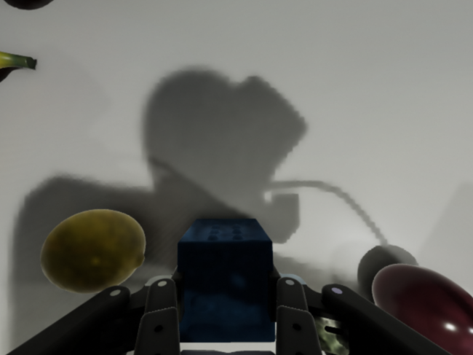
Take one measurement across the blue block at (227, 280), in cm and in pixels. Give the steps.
True span: about 4.7 cm
Edge pixels: (184, 282), (267, 279)
Span in the image = sqrt((267 - 184)^2 + (282 - 279)^2) = 83 px
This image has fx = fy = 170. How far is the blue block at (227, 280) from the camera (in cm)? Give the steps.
Depth = focal length * true span / span in the image = 170 * 4.7 / 83 = 9.6 cm
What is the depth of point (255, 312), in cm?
9.6
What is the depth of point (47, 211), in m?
0.151
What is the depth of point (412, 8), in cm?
16.2
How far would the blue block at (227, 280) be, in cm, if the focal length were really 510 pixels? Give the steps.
Depth = focal length * true span / span in the image = 510 * 4.7 / 83 = 28.9 cm
